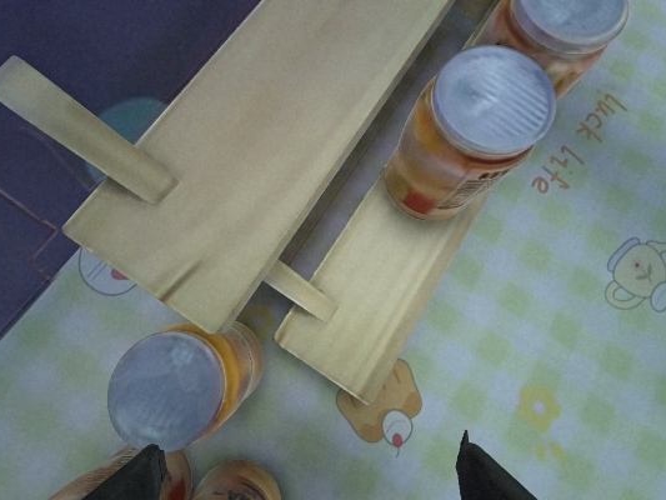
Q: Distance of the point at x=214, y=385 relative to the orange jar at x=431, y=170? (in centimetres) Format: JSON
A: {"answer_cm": 15.6}
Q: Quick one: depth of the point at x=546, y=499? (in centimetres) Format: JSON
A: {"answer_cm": 22.4}
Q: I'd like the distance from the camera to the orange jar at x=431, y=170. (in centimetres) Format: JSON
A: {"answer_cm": 15.8}
